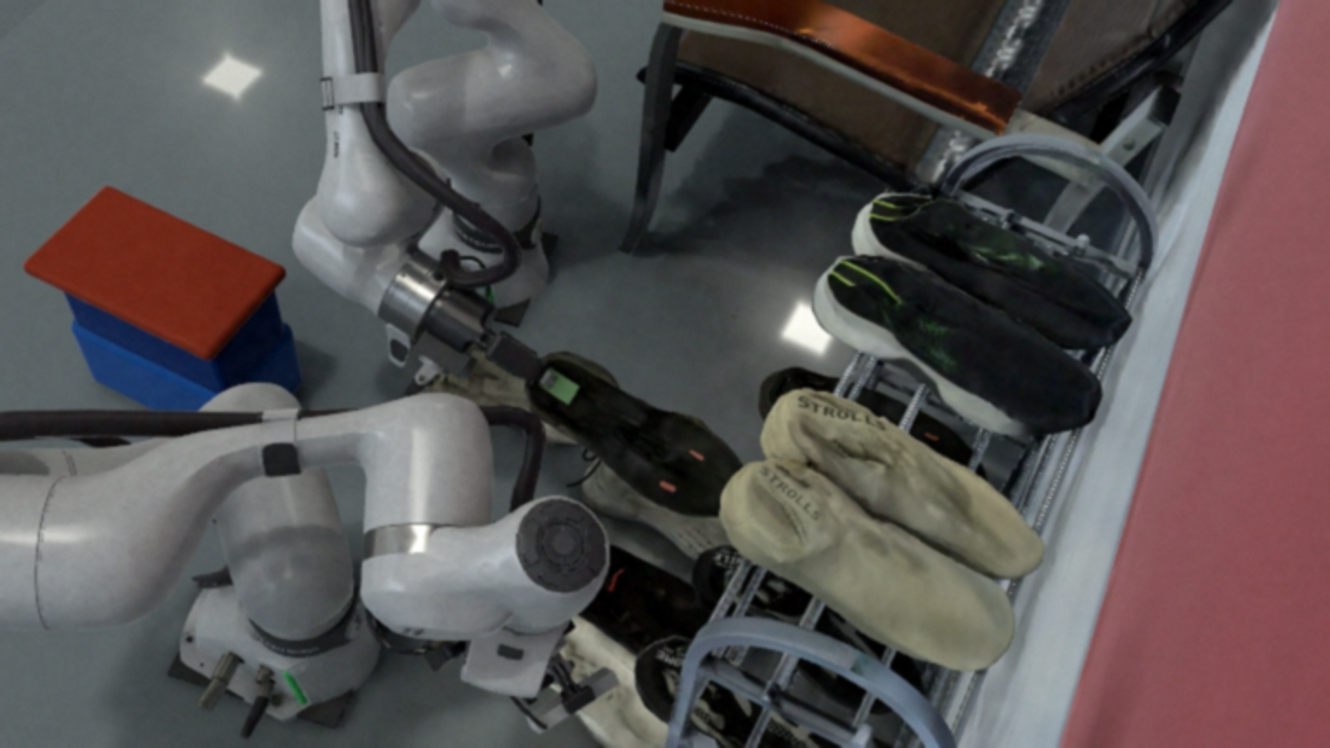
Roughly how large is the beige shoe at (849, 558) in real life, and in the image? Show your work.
Physical span ≈ 25.3 cm
Endpoints: (728, 483), (1004, 653)
Span in pixels = √((1004 − 728)² + (653 − 483)²) = 324 px
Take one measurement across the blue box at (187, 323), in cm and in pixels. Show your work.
Physical span ≈ 34.5 cm
Endpoints: (34, 252), (303, 377)
Span in pixels = √((303 − 34)² + (377 − 252)²) = 297 px
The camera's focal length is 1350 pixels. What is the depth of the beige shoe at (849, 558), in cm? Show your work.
Distance from the camera = focal length × physical span ÷ span in pixels = 1350 × 25.3 ÷ 324 = 105.4 cm
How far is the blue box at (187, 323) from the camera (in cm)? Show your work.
Distance from the camera = focal length × physical span ÷ span in pixels = 1350 × 34.5 ÷ 297 = 156.8 cm
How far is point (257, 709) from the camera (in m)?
1.47
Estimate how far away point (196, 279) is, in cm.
156.3
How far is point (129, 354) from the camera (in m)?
1.63
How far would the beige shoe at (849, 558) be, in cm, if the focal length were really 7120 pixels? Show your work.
Distance from the camera = focal length × physical span ÷ span in pixels = 7120 × 25.3 ÷ 324 = 556.0 cm
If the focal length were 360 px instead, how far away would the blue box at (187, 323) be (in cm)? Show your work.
Distance from the camera = focal length × physical span ÷ span in pixels = 360 × 34.5 ÷ 297 = 41.8 cm
